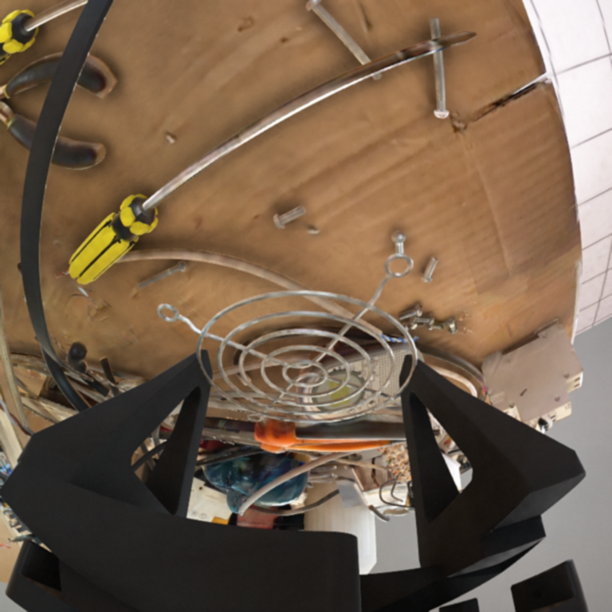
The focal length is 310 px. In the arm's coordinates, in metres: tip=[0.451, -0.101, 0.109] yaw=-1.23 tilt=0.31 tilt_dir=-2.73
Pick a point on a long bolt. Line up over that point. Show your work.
Long bolt: at (438, 76)
Where the gripper would land: (306, 260)
Error right in the picture ≈ 0.048 m
Error up in the picture ≈ 0.097 m
Picture right, in the arm's axes = (cos(yaw), sin(yaw)) = (cos(-1.23), sin(-1.23)) = (0.334, -0.942)
Picture up, in the arm's axes = (-sin(yaw), cos(yaw)) = (0.942, 0.334)
Move = error right × picture right + error up × picture up = 0.048 × (0.334, -0.942) + 0.097 × (0.942, 0.334) = (0.107, -0.013) m
Target = tip + move = (0.451, -0.101) + (0.107, -0.013) = (0.558, -0.114) m
Length of the move = √(0.107² + (-0.013)²) = 0.108 m
Already lined up (within 0.02 m)? 0.108 ≥ 0.02, so no
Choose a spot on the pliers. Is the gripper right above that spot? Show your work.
Pliers: at (84, 158)
Where the gripper would land: (306, 260)
Error right in the picture ≈ -0.094 m
Error up in the picture ≈ 0.072 m
Picture right, in the arm's axes = (cos(yaw), sin(yaw)) = (cos(-1.23), sin(-1.23)) = (0.334, -0.942)
Picture up, in the arm's axes = (-sin(yaw), cos(yaw)) = (0.942, 0.334)
Move = error right × picture right + error up × picture up = -0.094 × (0.334, -0.942) + 0.072 × (0.942, 0.334) = (0.036, 0.113) m
Target = tip + move = (0.451, -0.101) + (0.036, 0.113) = (0.487, 0.012) m
Length of the move = √(0.036² + 0.113²) = 0.119 m
Lined up (within 0.02 m)? 0.119 ≥ 0.02, so no
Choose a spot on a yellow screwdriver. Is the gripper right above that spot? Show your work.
Yellow screwdriver: at (131, 215)
Where the gripper would land: (306, 260)
Error right in the picture ≈ -0.075 m
Error up in the picture ≈ 0.043 m
Picture right, in the arm's axes = (cos(yaw), sin(yaw)) = (cos(-1.23), sin(-1.23)) = (0.334, -0.942)
Picture up, in the arm's axes = (-sin(yaw), cos(yaw)) = (0.942, 0.334)
Move = error right × picture right + error up × picture up = -0.075 × (0.334, -0.942) + 0.043 × (0.942, 0.334) = (0.015, 0.085) m
Target = tip + move = (0.451, -0.101) + (0.015, 0.085) = (0.466, -0.016) m
Length of the move = √(0.015² + 0.085²) = 0.086 m
Lined up (within 0.02 m)? 0.086 ≥ 0.02, so no
